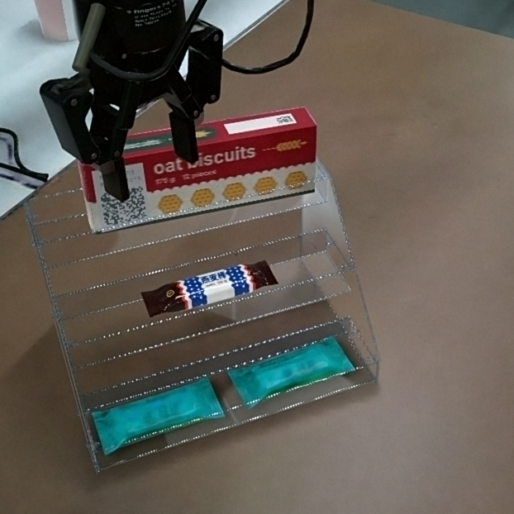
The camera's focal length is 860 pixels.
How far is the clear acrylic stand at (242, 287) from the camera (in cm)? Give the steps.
Physical size ≈ 31.4 cm
Edge pixels: (58, 337), (353, 258)
Apparent size = √((353 − 58)² + (337 − 258)²) = 305 px
Distance = focal length × physical size ÷ apparent size = 860 × 31.4 ÷ 305 = 88.5 cm
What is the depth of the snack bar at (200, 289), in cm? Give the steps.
Physical size ≈ 13.9 cm
Edge pixels: (145, 305), (271, 271)
Apparent size = √((271 − 145)² + (305 − 271)²) = 131 px
Distance = focal length × physical size ÷ apparent size = 860 × 13.9 ÷ 131 = 91.3 cm
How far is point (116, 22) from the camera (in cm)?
53.7
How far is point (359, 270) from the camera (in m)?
1.066
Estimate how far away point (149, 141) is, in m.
0.849
